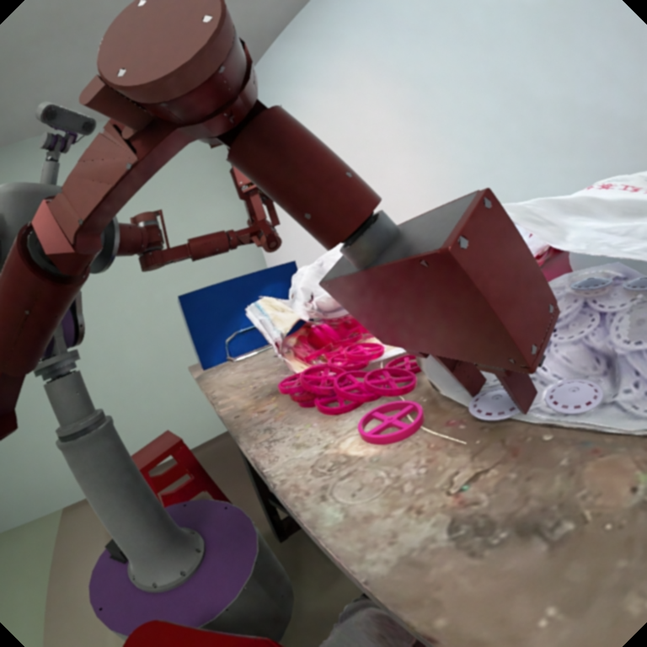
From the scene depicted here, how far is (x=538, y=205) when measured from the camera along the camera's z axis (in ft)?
0.65

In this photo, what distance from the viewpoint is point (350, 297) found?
8.91 inches

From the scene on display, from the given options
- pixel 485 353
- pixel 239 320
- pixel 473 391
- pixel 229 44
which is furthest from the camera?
pixel 239 320

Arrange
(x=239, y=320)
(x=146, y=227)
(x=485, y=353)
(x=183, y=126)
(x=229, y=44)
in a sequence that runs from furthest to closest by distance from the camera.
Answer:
(x=239, y=320), (x=146, y=227), (x=485, y=353), (x=183, y=126), (x=229, y=44)

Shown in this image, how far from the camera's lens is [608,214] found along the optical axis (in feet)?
0.60

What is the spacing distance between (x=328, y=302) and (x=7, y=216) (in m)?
0.65

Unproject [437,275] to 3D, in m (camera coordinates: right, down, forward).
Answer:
(0.049, -0.020, 0.122)

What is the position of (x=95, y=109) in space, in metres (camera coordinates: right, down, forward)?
(-0.088, -0.083, 0.073)

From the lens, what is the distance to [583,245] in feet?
0.53

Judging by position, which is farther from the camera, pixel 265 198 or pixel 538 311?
pixel 265 198

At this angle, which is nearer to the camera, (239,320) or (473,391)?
(473,391)

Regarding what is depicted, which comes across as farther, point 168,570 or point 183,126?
point 168,570

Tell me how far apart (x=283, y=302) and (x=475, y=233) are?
18.01 inches

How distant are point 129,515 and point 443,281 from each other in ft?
2.44

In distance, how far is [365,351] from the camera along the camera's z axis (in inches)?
18.49

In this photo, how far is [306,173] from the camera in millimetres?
145

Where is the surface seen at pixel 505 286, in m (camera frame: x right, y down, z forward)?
(0.078, -0.016, 0.114)

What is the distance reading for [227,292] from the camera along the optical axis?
0.91m

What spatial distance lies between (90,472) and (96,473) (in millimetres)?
14

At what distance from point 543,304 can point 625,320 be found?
0.16 metres

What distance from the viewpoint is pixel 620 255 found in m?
0.13

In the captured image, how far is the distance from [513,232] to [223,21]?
14.5 cm

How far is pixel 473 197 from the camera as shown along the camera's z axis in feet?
0.38
